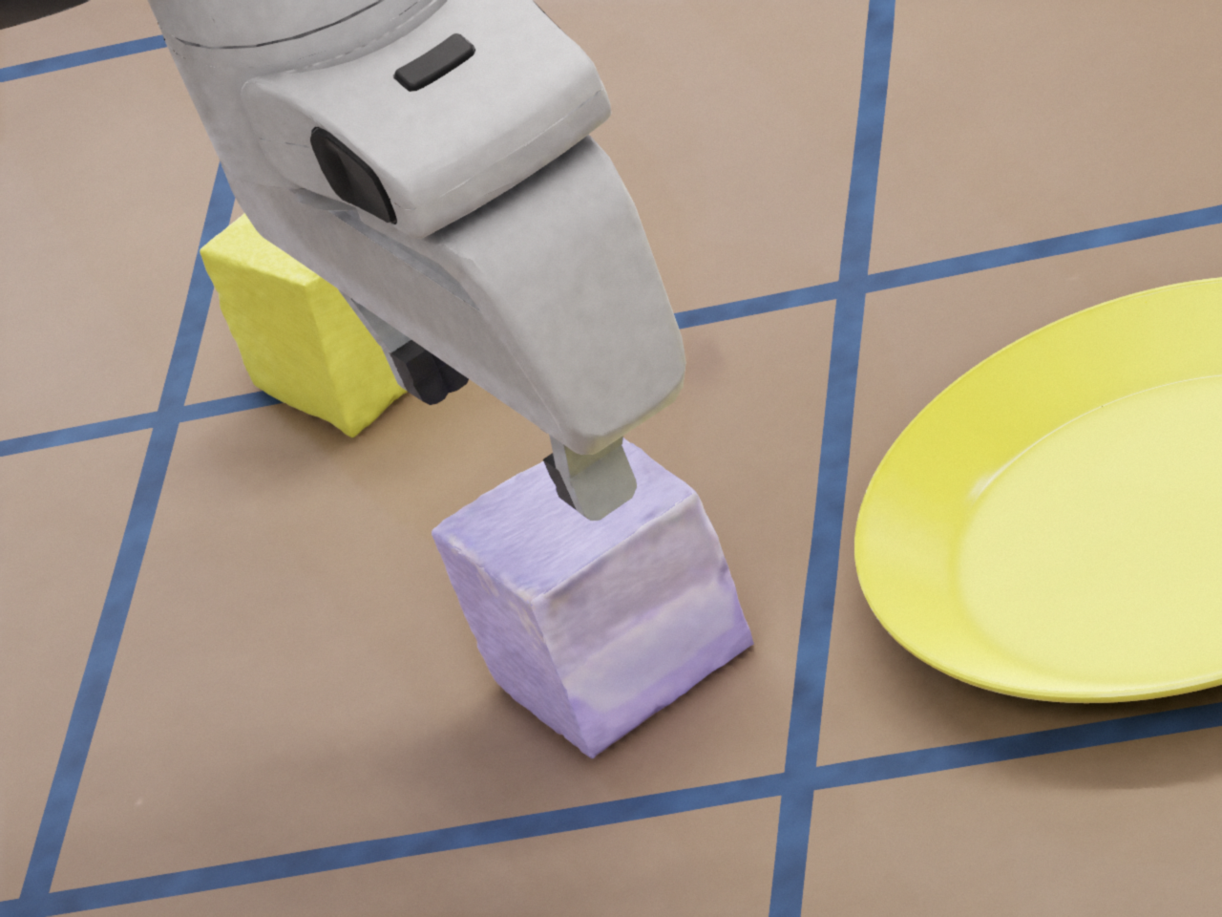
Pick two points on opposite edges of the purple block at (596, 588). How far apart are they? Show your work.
True size ~ 7.9 cm
Opposite edges: (526, 469), (666, 706)
Size in pixels = sqrt((666 - 526)**2 + (706 - 469)**2) = 275 px
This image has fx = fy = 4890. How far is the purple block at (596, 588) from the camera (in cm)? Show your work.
Distance from the camera = focal length * true size / size in pixels = 4890 * 7.9 / 275 = 140.5 cm
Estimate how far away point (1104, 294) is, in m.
1.50
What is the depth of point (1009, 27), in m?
1.64
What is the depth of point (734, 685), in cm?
140.8
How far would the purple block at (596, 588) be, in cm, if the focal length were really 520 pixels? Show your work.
Distance from the camera = focal length * true size / size in pixels = 520 * 7.9 / 275 = 14.9 cm
